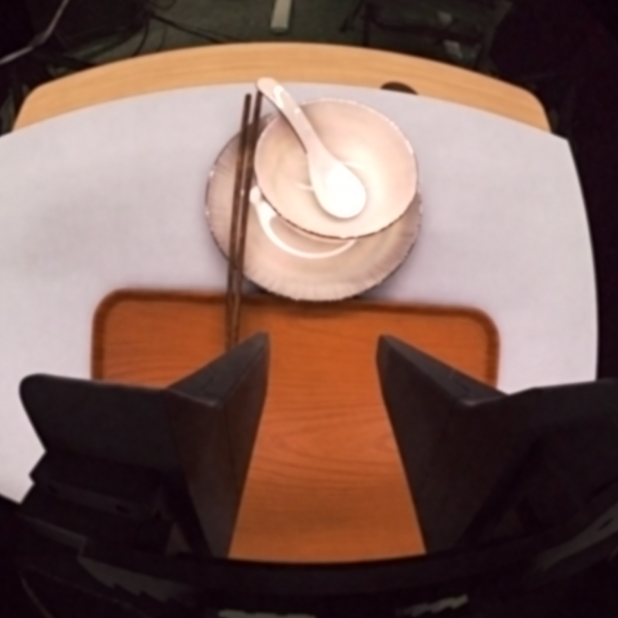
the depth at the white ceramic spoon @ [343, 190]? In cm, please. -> It's roughly 26.6 cm from the lens.
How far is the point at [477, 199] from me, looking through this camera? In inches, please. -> The depth is 11.6 in.
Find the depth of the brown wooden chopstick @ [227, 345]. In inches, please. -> Around 9.3 in.
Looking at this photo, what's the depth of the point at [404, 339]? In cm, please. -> It's 27.6 cm away.
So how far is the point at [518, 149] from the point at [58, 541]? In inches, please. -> That's roughly 18.1 in.
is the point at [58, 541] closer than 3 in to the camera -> yes
